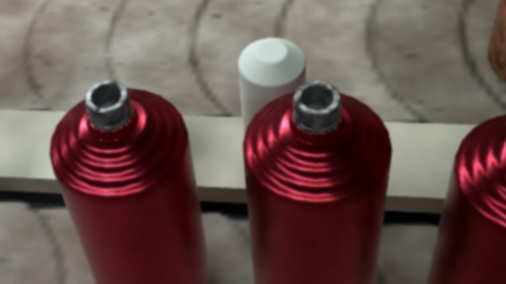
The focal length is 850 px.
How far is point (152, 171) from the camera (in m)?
0.457
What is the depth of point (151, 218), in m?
0.473
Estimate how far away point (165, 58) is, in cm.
74.3
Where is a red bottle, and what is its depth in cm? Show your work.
Position in the image: (298, 142)
Edge pixels: (246, 201), (383, 219)
Size in the image = √((383 − 246)² + (219 − 201)²) = 138 px
True size ≈ 7.7 cm
Depth = focal length × true size ÷ size in the image = 850 × 7.7 ÷ 138 = 47.4 cm
